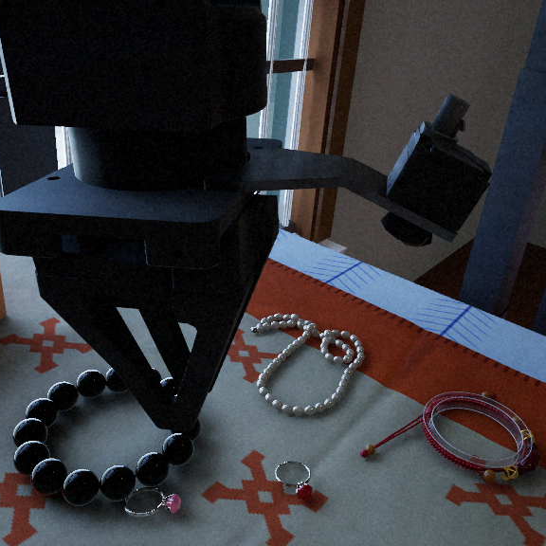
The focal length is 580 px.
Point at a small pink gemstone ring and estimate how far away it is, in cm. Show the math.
Location: (172, 500)
Edge pixels: (124, 501), (181, 501)
Span in the image = 181 - 124 = 57 px
True span ~ 2.6 cm
Distance from the camera = focal length * true span / span in the image = 580 * 2.6 / 57 = 26.5 cm
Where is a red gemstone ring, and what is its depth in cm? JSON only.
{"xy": [307, 489], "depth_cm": 27.6}
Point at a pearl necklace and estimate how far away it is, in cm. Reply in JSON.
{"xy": [308, 326], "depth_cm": 40.2}
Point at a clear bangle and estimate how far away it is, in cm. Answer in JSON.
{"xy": [479, 404], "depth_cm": 35.0}
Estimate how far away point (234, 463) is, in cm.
29.5
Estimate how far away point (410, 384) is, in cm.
37.0
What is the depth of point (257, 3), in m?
0.199
